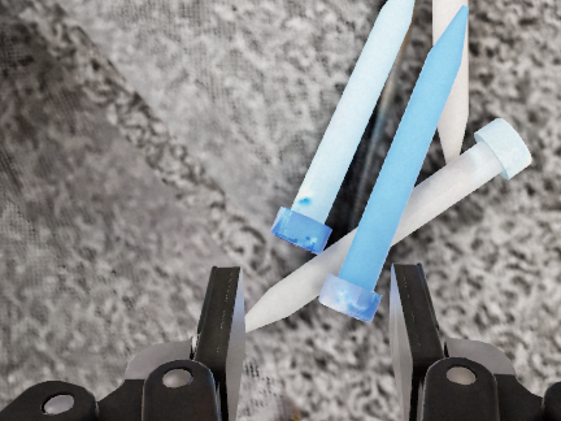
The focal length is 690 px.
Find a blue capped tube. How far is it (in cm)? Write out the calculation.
Position in the image: (391, 196)
Endpoints: (343, 313), (466, 6)
Apparent size = sqrt((466 - 343)^2 + (313 - 6)^2) = 331 px
Real size: about 12.5 cm
Distance from the camera = focal length * real size / apparent size = 690 * 12.5 / 331 = 26.1 cm
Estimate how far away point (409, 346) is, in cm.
12.8
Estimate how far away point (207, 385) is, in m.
0.114
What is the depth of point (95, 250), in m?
0.281
